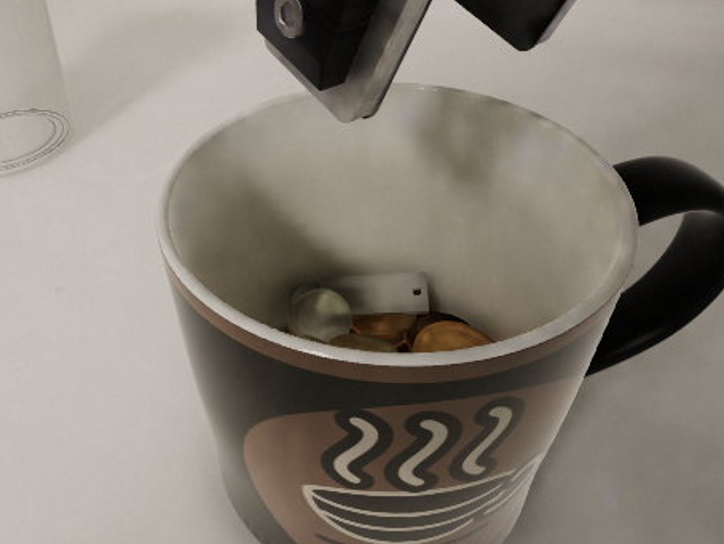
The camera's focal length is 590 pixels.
**For this image, determine the depth of the surface at x=369, y=284. [centimeters] Return JSON.**
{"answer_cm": 18.0}

**Which is closer to the camera if you compare the black mug at x=458, y=184 and the surface at x=584, y=192? Return JSON.**
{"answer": "surface at x=584, y=192"}

**The surface at x=380, y=99 — depth in centimeters? Return JSON.**
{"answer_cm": 8.7}

**the depth at the surface at x=161, y=295 in centimeters? Return JSON.**
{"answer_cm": 21.4}

**Find which of the surface at x=286, y=372 and the surface at x=179, y=447 lies farther from the camera. Return JSON.**
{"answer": "surface at x=179, y=447"}

**Using depth, how far is the black mug at x=458, y=184 from the surface at x=584, y=192 in centimeters? Return JSON.**
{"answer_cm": 3.8}

**From this vantage point, how far off is the surface at x=85, y=209 in centimeters? Return JSON.**
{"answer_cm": 25.1}

